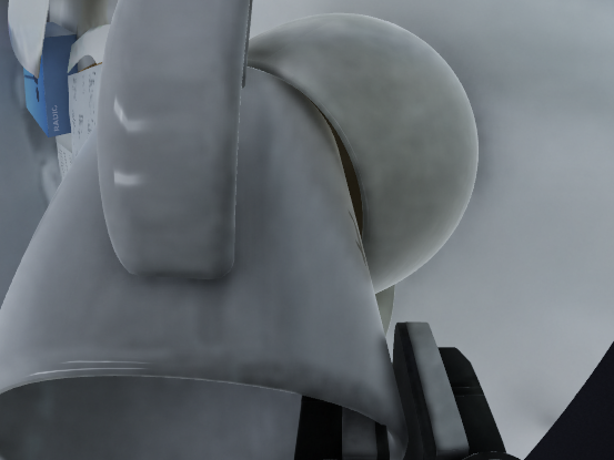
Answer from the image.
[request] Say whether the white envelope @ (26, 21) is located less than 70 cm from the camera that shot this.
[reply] yes
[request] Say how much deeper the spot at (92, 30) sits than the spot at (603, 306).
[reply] 18.7 cm
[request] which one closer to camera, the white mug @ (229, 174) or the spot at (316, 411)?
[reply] the white mug @ (229, 174)
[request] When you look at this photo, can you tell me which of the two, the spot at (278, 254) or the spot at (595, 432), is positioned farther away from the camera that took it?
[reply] the spot at (595, 432)
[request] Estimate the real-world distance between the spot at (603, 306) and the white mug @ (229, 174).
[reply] 19.3 cm
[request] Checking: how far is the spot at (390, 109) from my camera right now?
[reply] 11.8 cm
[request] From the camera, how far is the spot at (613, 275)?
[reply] 15.7 cm
